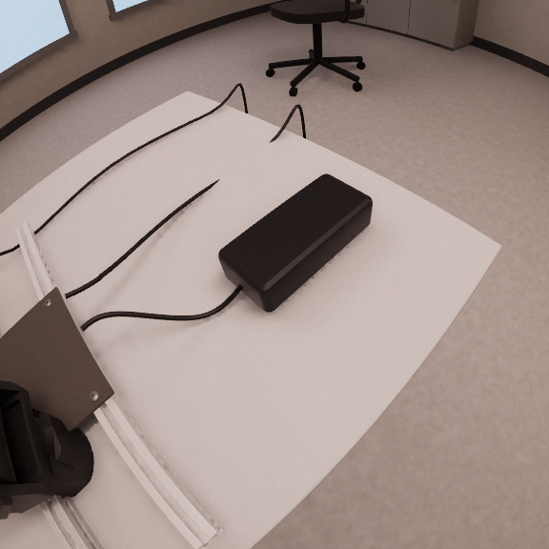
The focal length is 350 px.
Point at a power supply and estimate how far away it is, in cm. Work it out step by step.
Location: (337, 219)
Opposite edges: (273, 209), (324, 265)
Size in the image = √((324 - 273)² + (265 - 209)²) = 76 px
Actual size ≈ 6.2 cm
Distance from the camera = focal length · actual size / size in the image = 350 · 6.2 / 76 = 28.6 cm
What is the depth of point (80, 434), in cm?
20.5
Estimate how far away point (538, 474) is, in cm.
68.1
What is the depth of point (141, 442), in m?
0.193
